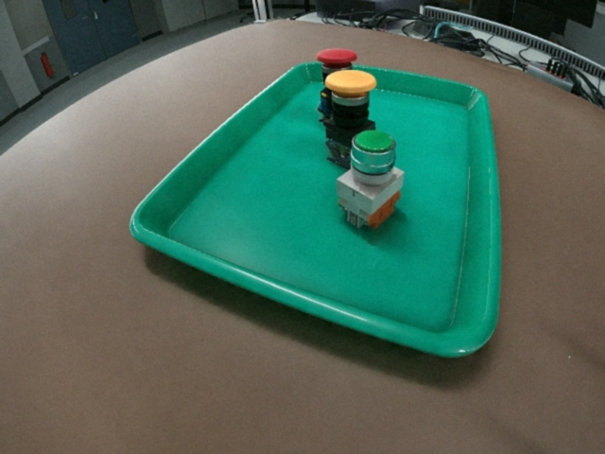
Q: The spot at pixel column 438, row 386 or the push button @ column 374, row 172: which one is farther away from the camera?
A: The farther one is the push button @ column 374, row 172.
Q: What distance separates the spot at pixel column 143, row 240 from the camera? Give it in inches.
A: About 7.5 inches from the camera.
Q: In this picture, how far from the camera is the spot at pixel column 337, row 450? Give it in inches.
A: Approximately 4.8 inches.
Q: Does the spot at pixel column 132, row 319 lie beyond 3 inches of the camera?
A: yes
Q: Camera-to-spot at pixel column 337, row 378 range? Give it in inches.
A: Somewhere near 5.9 inches.
Q: Camera-to-spot at pixel column 540, row 291 range? Give it in inches.
A: The camera is 6.4 inches from the spot at pixel column 540, row 291.
Q: How far does the camera sit from the spot at pixel column 489, row 304? Give it in inches.
A: Roughly 5.4 inches from the viewpoint.
